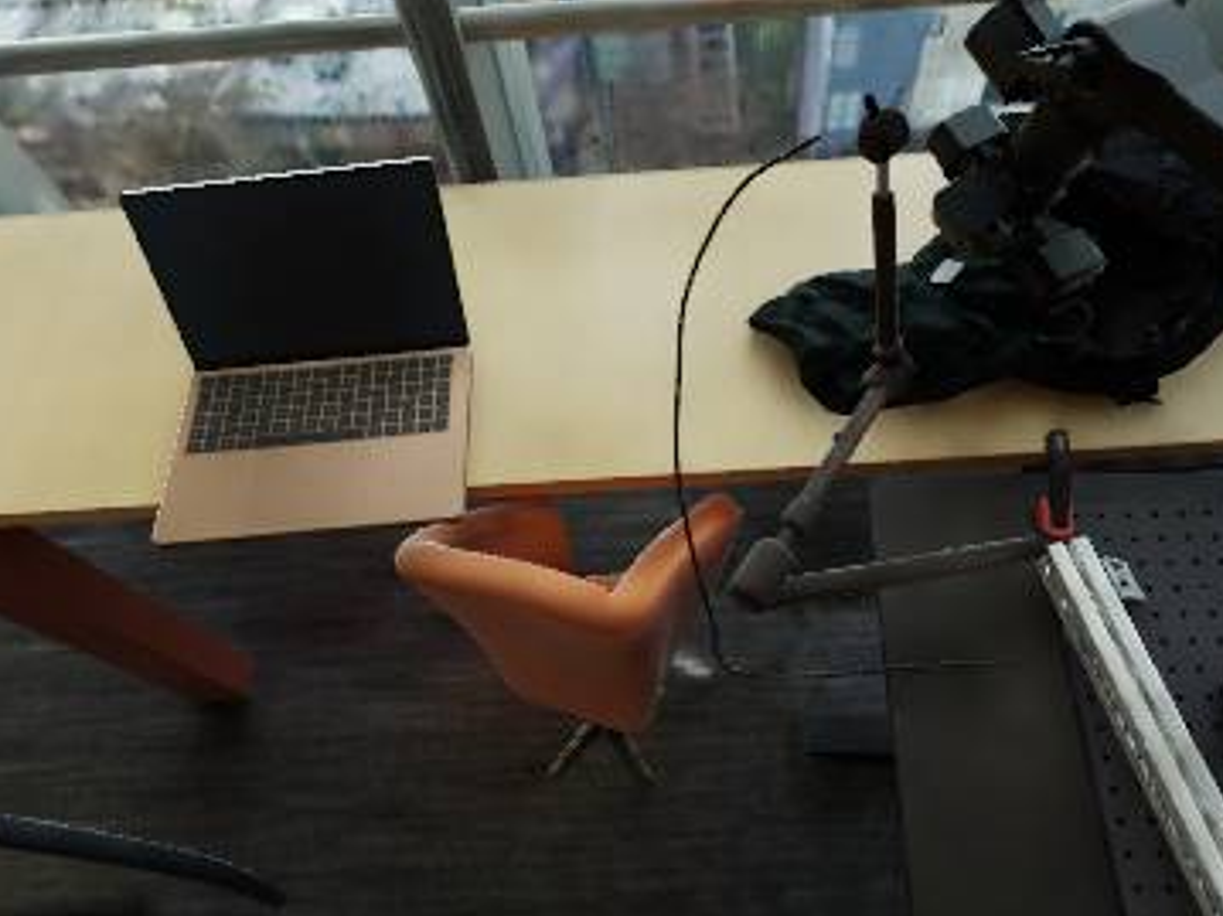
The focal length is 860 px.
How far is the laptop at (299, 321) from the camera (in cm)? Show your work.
Real size ~ 37.2 cm
Opposite edges: (285, 174), (321, 534)
Apparent size = sqrt((321 - 285)**2 + (534 - 174)**2) = 362 px
Distance from the camera = focal length * real size / apparent size = 860 * 37.2 / 362 = 88.4 cm
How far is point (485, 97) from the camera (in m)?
1.142
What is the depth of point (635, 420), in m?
0.954
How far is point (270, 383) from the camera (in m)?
0.987
